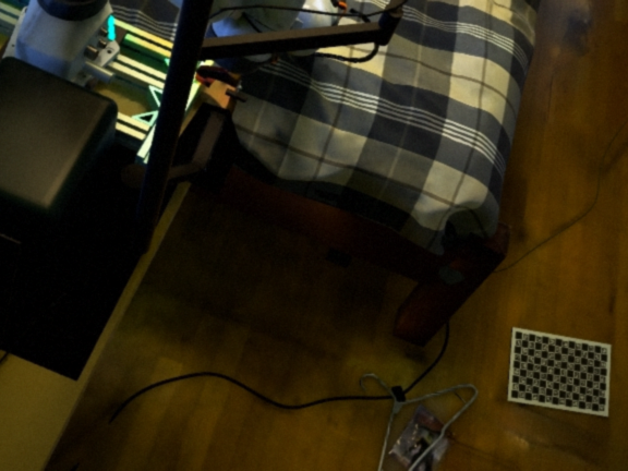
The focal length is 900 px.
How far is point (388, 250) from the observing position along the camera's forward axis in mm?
2105

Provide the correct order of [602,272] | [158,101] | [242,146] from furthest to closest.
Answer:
[602,272] → [242,146] → [158,101]

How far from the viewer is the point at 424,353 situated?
7.881 feet

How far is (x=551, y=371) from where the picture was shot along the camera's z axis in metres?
2.442

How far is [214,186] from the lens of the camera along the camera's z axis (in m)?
1.602

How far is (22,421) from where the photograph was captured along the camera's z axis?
129.6cm

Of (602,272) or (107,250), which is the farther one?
(602,272)

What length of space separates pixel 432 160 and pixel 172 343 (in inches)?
31.33

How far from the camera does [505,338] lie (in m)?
2.501

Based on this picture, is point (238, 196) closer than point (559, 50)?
Yes

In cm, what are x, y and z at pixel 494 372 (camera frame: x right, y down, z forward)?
(48.5, 36.8, 243.4)

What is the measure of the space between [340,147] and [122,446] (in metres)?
0.842

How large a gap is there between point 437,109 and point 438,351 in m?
0.760

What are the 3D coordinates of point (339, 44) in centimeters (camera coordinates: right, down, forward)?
(3.4, -25.5, 120.3)

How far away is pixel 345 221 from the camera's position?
206.3 centimetres

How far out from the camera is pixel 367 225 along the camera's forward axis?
2.051m

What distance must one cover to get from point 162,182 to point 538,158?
1.844 meters

